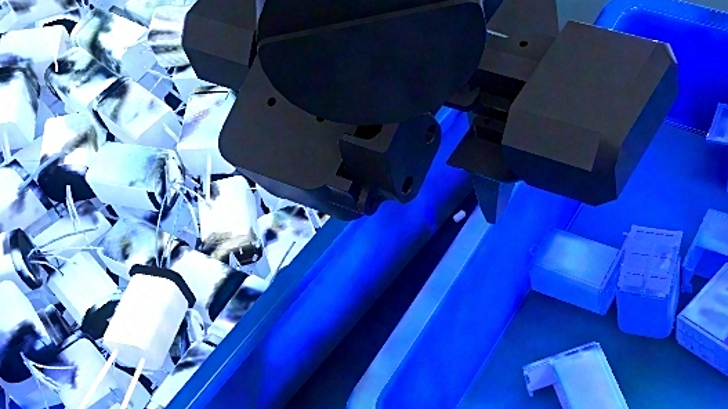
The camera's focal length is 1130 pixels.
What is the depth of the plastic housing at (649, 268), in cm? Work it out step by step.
True size ≈ 5.4 cm
Opposite edges: (640, 335), (656, 228)
Apparent size = √((656 - 640)² + (335 - 228)²) = 108 px
Depth = focal length × true size / apparent size = 1130 × 5.4 / 108 = 56.5 cm
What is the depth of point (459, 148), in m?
0.410
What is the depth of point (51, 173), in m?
0.591
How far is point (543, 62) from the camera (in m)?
0.382
